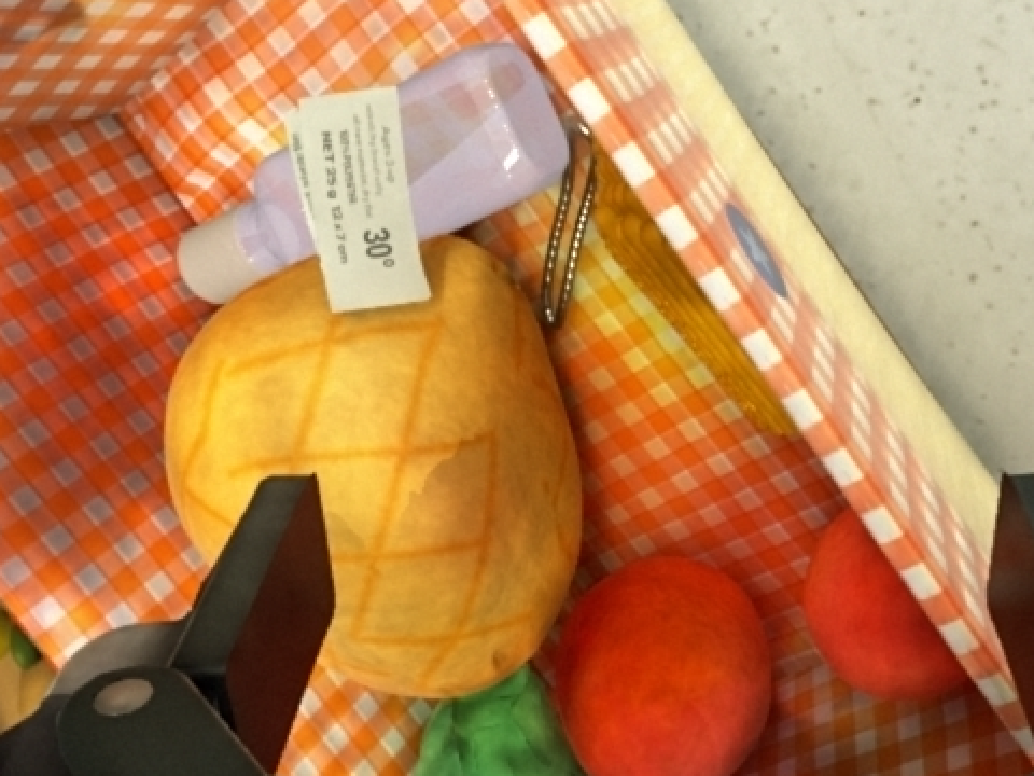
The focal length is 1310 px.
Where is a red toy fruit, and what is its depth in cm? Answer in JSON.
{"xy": [673, 738], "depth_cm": 27.2}
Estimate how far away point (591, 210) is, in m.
0.294
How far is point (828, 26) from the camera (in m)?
0.267
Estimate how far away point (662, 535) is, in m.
0.320
